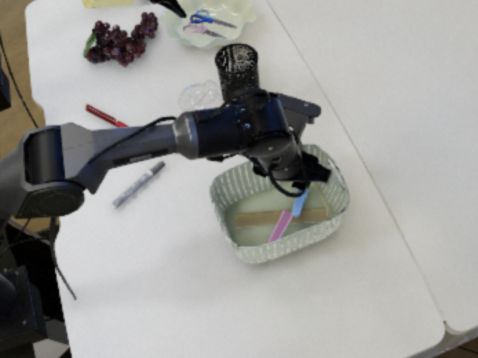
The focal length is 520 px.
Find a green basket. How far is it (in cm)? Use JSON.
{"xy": [295, 238], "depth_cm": 80.1}
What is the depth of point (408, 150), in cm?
94.1
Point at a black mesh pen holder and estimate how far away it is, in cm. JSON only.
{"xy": [252, 72], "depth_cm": 95.7}
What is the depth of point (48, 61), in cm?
118.4
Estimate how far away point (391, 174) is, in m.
0.922
